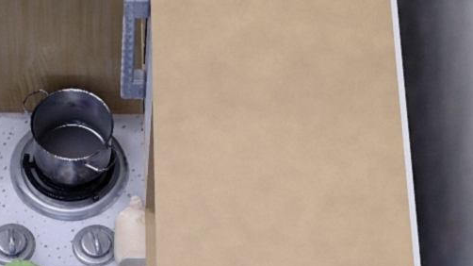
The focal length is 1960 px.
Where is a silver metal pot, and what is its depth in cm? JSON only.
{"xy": [79, 141], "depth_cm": 228.1}
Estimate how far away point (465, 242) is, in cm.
186.3
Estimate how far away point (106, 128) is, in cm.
226.7
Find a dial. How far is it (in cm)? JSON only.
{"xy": [12, 246], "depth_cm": 221.0}
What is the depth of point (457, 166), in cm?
190.4
